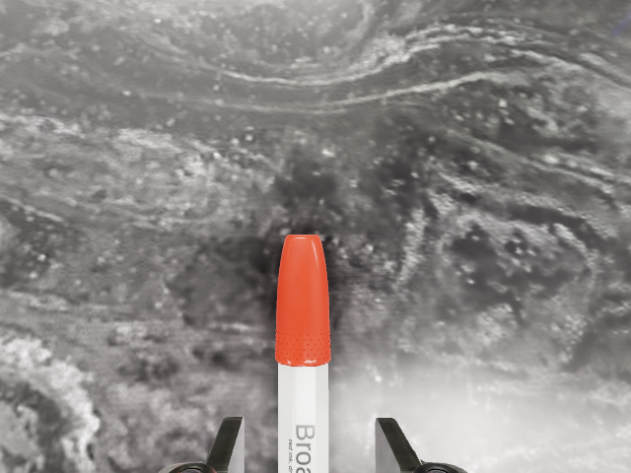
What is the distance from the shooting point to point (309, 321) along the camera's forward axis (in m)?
0.166

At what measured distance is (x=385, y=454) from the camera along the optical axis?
126 mm

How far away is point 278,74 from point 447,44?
75 millimetres

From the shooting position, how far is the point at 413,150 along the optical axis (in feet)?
0.616

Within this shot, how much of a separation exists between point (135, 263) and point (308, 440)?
0.328 feet

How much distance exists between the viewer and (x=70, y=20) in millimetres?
182

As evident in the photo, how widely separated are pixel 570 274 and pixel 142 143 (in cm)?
19.2

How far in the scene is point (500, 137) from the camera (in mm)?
190

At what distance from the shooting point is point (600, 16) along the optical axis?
19.4cm

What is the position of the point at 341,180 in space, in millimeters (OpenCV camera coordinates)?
(11, -24, 186)

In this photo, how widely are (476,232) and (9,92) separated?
8.25 inches

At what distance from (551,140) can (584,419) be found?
11.9cm

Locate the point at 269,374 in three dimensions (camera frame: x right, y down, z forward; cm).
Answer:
(-1.9, 5.8, 18.2)

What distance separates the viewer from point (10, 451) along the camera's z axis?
6.90 inches

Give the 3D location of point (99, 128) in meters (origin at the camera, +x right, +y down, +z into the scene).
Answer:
(-0.093, -0.046, 0.181)

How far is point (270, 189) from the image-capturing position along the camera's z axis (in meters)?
0.184

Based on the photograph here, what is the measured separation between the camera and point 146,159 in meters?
0.182
